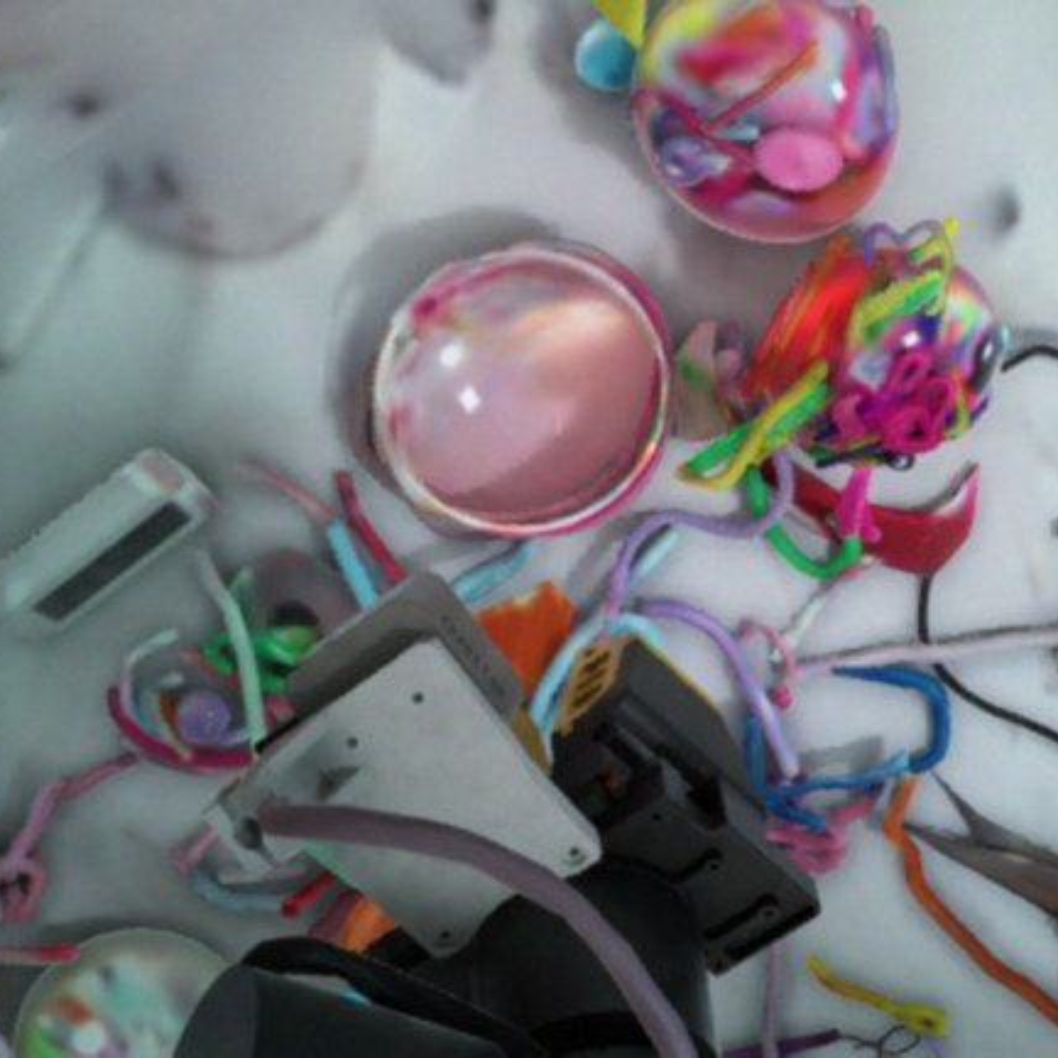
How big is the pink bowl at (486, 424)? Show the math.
Real size ≈ 10.1 cm
Opposite edges: (501, 250), (522, 536)
Apparent size = √((522 − 501)² + (536 − 250)²) = 287 px
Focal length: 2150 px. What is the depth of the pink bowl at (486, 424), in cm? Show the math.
Distance = focal length × real size ÷ apparent size = 2150 × 10.1 ÷ 287 = 75.7 cm
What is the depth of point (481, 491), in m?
0.792
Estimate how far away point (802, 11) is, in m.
0.714
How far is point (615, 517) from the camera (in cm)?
76.6
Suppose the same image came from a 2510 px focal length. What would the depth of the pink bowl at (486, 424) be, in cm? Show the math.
Distance = focal length × real size ÷ apparent size = 2510 × 10.1 ÷ 287 = 88.3 cm
